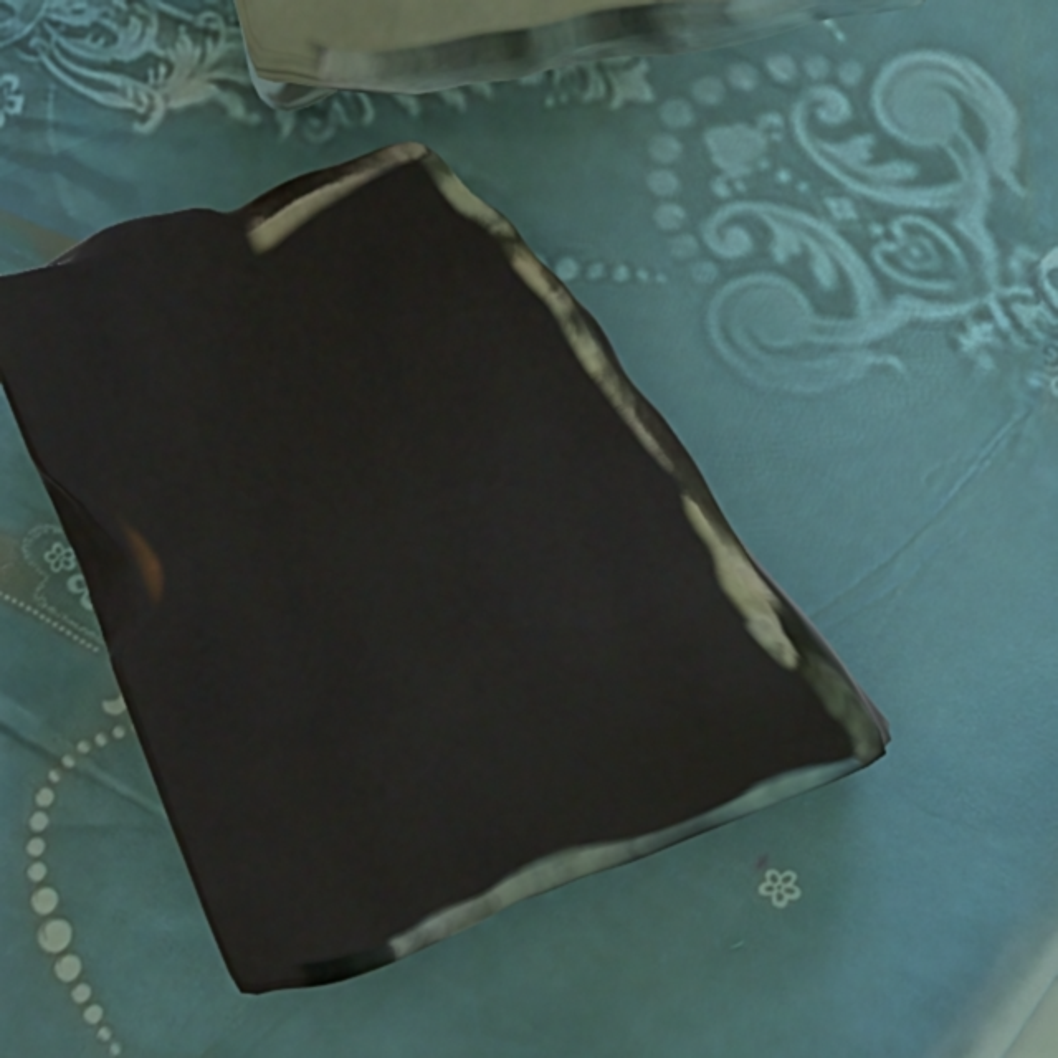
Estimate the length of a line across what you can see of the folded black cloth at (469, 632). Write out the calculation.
Actual size ≈ 34.2 cm
Edges: (284, 181), (572, 881)
Size in pixels = √((572 − 284)² + (881 − 181)²) = 757 px
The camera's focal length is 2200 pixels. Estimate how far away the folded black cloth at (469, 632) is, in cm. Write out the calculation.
Depth = focal length × actual size ÷ size in pixels = 2200 × 34.2 ÷ 757 = 99.4 cm
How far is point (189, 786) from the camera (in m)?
0.955
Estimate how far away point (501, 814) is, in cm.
98.1
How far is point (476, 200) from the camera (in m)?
1.021
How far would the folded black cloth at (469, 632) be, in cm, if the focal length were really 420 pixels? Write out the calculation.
Depth = focal length × actual size ÷ size in pixels = 420 × 34.2 ÷ 757 = 19.0 cm
